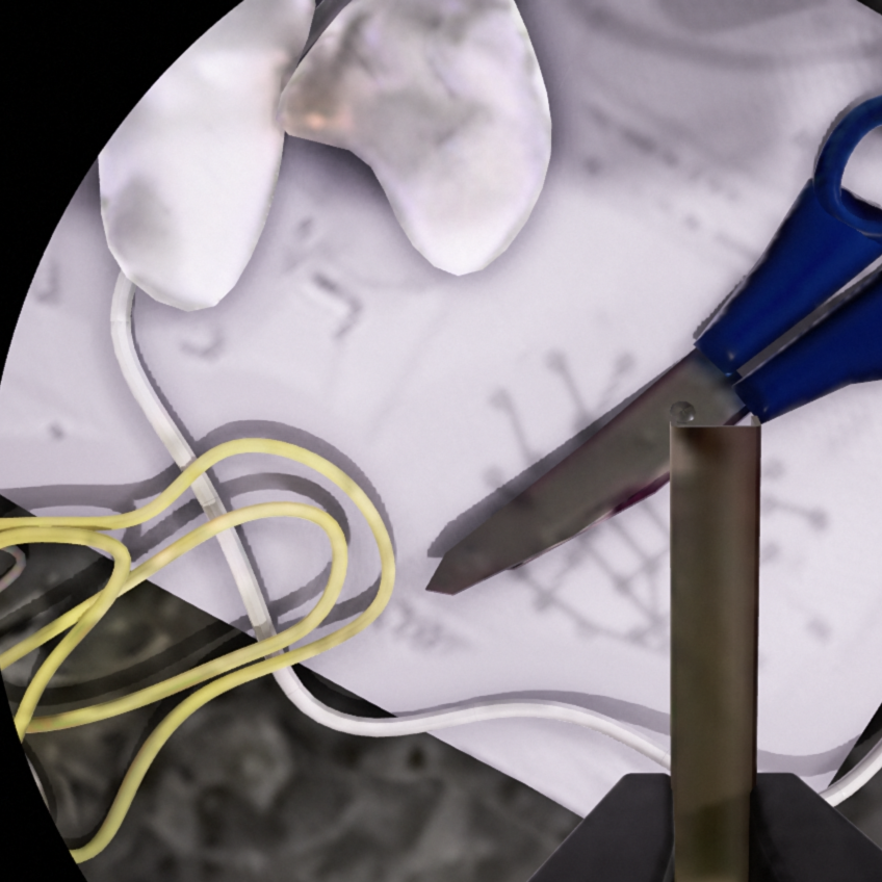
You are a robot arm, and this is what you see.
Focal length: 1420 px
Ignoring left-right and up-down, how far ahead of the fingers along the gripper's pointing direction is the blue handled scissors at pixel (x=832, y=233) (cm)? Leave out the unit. 15.7
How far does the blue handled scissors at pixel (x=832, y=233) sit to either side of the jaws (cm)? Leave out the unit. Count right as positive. 3.0
